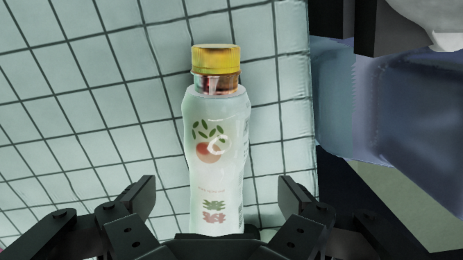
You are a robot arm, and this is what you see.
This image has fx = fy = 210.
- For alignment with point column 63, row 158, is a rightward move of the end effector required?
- No.
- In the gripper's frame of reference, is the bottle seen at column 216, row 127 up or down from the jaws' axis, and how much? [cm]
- 4.0 centimeters up.
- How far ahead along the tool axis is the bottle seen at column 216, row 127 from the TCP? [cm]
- Approximately 1.2 centimeters.
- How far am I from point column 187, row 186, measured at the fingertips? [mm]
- Approximately 120 millimeters.
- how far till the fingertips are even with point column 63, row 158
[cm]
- Approximately 9.0 centimeters.
